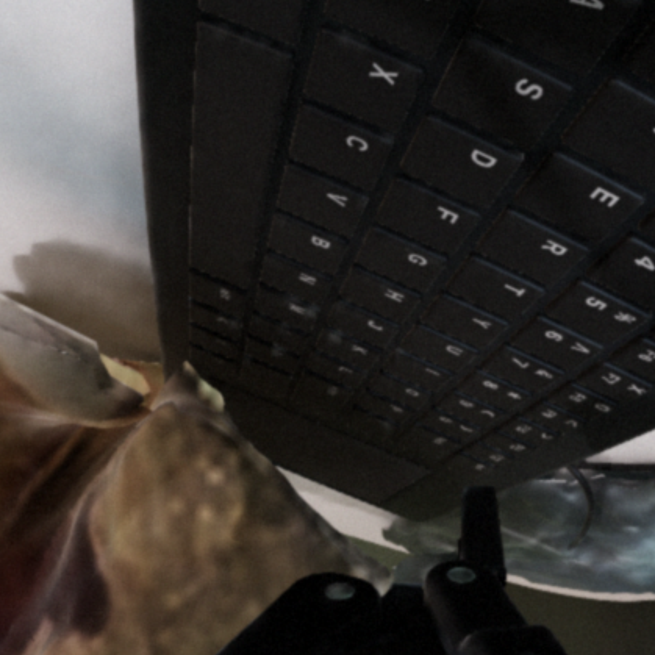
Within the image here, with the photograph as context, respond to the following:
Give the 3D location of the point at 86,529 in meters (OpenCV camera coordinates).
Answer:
(-0.068, 0.055, 0.206)

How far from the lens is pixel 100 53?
0.499 ft

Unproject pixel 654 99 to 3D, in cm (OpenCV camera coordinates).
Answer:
(4.2, -3.0, 9.3)

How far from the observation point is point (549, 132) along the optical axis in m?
0.11

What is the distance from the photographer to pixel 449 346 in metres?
0.18

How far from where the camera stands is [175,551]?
18.8 cm

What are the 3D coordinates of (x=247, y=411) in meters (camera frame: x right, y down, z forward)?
(-0.032, 0.033, 0.307)

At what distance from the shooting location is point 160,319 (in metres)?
0.25

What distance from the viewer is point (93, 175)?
20.1cm

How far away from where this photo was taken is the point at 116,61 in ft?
0.50

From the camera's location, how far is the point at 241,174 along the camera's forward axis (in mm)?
149

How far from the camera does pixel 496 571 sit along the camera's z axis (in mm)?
122
